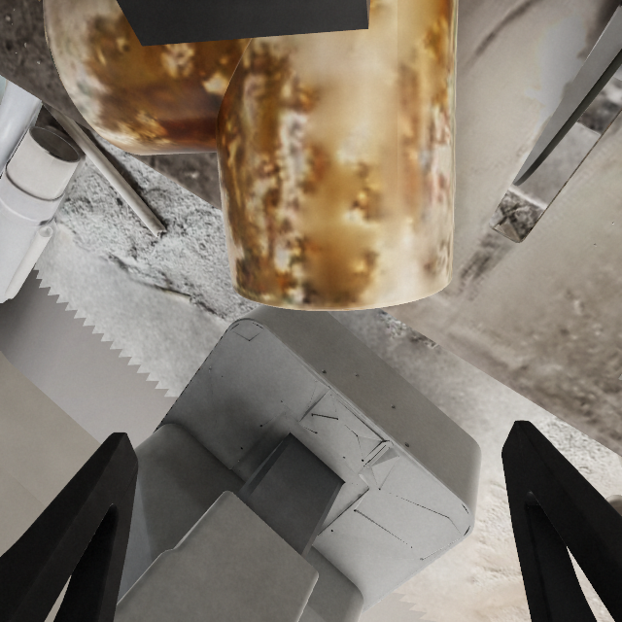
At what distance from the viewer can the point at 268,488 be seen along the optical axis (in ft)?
2.486

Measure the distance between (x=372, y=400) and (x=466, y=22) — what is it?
2.296 ft

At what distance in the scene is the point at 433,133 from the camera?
15.9 centimetres

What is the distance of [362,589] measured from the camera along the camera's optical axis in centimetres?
91.6

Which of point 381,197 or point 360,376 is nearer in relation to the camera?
point 381,197

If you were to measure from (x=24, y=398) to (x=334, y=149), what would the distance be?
5.095 feet

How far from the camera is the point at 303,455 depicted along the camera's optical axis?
2.798 feet

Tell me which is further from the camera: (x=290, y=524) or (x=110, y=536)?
(x=290, y=524)

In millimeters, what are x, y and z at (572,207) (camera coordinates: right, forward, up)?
(103, 207, 41)

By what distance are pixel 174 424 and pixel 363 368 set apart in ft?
1.178

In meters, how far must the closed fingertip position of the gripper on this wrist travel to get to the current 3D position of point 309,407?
0.735

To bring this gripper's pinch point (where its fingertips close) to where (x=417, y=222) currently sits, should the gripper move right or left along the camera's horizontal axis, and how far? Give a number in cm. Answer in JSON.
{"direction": "right", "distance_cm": 3.1}

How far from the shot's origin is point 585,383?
0.225 m

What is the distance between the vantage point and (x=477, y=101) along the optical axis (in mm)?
208

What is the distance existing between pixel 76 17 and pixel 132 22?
95 millimetres

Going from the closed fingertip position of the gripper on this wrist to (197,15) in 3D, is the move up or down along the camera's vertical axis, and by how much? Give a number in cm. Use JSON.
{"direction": "up", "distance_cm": 8.1}

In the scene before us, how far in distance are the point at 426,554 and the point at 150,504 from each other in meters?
0.448

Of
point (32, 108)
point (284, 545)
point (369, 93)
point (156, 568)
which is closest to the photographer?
point (369, 93)

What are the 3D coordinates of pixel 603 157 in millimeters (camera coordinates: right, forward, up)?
(111, 199, 58)

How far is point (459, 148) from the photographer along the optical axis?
0.215 m

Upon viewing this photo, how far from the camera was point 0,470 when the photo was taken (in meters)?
1.586

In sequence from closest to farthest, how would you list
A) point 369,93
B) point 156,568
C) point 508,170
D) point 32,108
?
point 369,93
point 508,170
point 156,568
point 32,108

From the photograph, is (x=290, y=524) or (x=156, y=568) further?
(x=290, y=524)

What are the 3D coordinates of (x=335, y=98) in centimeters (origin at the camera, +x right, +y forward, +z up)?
(0.7, 14.6, 5.9)

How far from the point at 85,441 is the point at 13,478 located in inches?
14.19

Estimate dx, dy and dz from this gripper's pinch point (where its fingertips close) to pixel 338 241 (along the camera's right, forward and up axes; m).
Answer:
(0.006, 0.034, 0.051)

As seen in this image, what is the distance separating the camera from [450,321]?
238 mm
